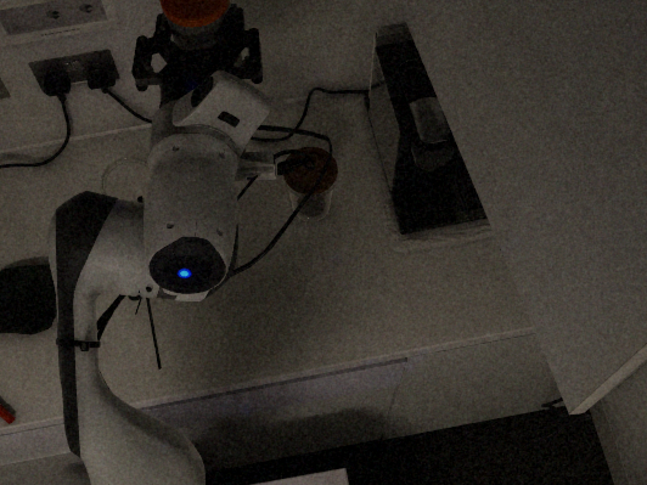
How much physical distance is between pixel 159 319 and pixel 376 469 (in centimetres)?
101.0

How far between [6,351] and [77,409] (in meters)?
0.807

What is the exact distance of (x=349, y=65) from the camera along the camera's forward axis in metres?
1.677

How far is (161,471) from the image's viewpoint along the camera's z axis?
0.769 m

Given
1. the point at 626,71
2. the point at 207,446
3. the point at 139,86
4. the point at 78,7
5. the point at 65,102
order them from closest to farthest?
1. the point at 626,71
2. the point at 139,86
3. the point at 78,7
4. the point at 65,102
5. the point at 207,446

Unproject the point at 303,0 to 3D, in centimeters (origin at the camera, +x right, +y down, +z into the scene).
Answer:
(-3.6, -42.3, 148.6)

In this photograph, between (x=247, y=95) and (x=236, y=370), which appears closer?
(x=247, y=95)

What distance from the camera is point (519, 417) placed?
2.362 meters

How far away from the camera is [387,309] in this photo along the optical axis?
154.2 cm

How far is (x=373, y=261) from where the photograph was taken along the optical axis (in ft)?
5.195

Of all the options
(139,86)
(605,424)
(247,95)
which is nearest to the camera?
(247,95)

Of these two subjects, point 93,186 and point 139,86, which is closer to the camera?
point 139,86

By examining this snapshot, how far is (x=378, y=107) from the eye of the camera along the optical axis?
157.7 cm

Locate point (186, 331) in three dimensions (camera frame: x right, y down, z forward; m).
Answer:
(-0.251, 0.163, 1.523)

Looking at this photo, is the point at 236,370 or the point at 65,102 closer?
the point at 236,370

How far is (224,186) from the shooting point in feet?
2.545

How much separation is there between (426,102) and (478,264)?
338 mm

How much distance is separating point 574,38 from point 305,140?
1115 millimetres

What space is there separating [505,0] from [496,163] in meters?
0.170

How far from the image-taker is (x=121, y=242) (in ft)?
2.638

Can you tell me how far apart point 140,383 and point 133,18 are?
63.6 centimetres

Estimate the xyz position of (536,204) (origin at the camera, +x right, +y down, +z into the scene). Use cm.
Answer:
(18.8, -3.3, 75.0)

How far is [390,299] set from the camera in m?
1.550
